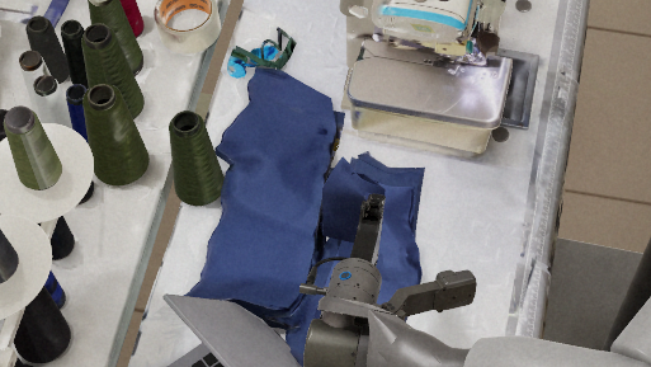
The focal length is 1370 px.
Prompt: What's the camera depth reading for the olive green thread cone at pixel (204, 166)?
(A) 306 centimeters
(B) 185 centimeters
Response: (B) 185 centimeters

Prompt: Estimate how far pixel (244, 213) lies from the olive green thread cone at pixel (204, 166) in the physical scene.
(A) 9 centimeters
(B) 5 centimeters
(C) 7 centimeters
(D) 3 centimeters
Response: (A) 9 centimeters

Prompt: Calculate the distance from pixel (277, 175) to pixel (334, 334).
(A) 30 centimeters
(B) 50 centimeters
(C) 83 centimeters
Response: (B) 50 centimeters

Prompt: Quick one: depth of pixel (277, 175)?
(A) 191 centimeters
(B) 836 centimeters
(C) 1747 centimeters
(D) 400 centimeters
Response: (A) 191 centimeters

